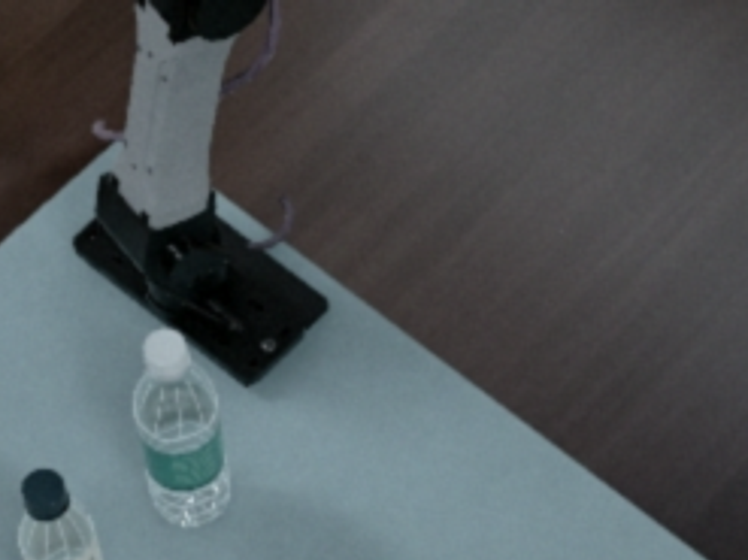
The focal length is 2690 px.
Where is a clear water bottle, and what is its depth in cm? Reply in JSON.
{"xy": [177, 443], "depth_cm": 193.6}
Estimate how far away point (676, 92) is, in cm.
312.6
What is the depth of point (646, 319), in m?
2.991
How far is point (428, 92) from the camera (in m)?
3.138
